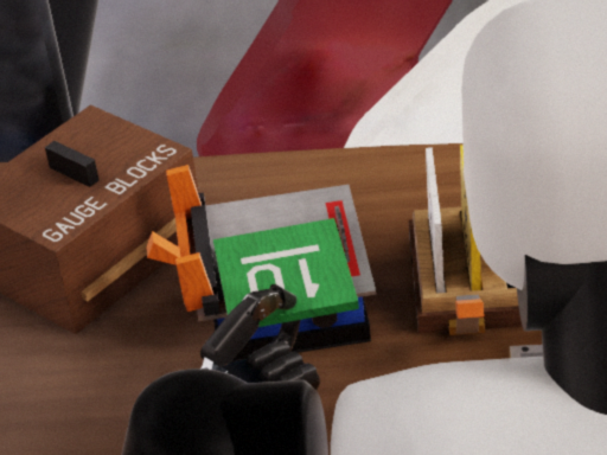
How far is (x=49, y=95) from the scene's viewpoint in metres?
2.156

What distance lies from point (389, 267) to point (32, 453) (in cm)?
38.7

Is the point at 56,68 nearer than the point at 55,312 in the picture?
No

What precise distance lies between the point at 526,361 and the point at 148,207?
0.702 meters

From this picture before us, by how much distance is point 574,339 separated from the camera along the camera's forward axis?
2.706 feet

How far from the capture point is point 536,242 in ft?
2.675

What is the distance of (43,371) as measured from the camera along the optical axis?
1.452 meters

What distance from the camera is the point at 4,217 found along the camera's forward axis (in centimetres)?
146.7

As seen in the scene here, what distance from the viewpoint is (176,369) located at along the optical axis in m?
1.440

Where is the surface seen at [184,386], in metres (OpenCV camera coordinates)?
(-0.067, 0.090, 0.891)

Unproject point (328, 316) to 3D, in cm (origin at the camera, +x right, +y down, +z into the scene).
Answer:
(2.3, 8.1, 141.7)

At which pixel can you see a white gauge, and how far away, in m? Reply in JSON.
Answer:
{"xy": [436, 224], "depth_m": 1.383}

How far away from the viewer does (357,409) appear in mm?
863

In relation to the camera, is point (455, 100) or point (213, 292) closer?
point (213, 292)

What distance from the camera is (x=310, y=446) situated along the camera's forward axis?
875 mm

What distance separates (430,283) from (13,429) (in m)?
0.398

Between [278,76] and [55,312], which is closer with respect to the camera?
[55,312]

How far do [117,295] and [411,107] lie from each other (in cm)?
110.2
